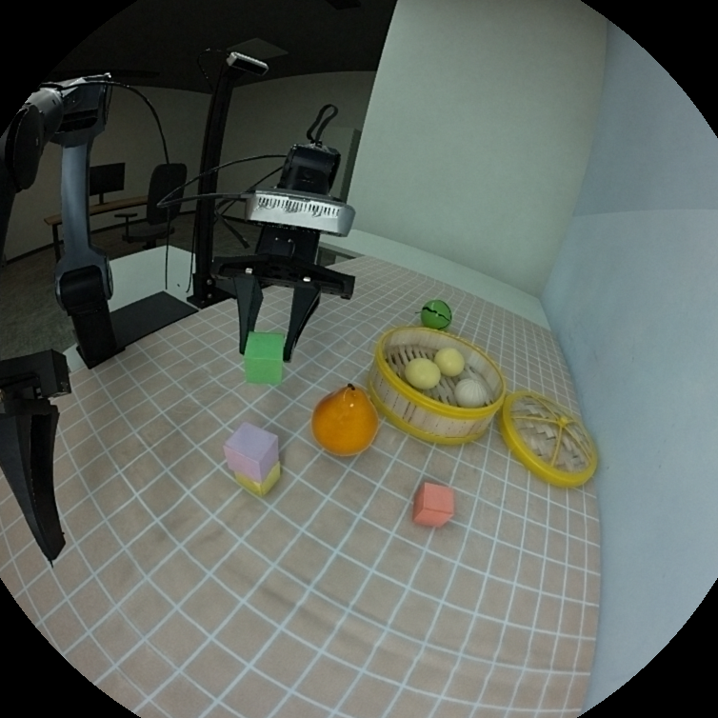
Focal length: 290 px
[request] The green watermelon seen at (436,309) or the pink cube seen at (434,505): which one is farther away from the camera?
[reply] the green watermelon
[request] Compute the depth of the point at (108,477) in camera coordinates.
[reply] 21.7 cm
[request] camera distance: the orange fruit seen at (355,417) less than the green cube seen at (270,345)?
[reply] no
[request] Tell which is farther away: the purple cube seen at (260,453) or the steamer lid seen at (562,448).
[reply] the steamer lid
[request] Give me the range from the camera to the white bun seen at (471,395).
[reply] 39.5 cm
[request] Straight-line distance, the purple cube seen at (260,453) to the green watermelon seen at (436,309)?
[reply] 50.7 cm
[request] What's the distance from my viewpoint to the point at (449,459)?
[reply] 36.0 cm
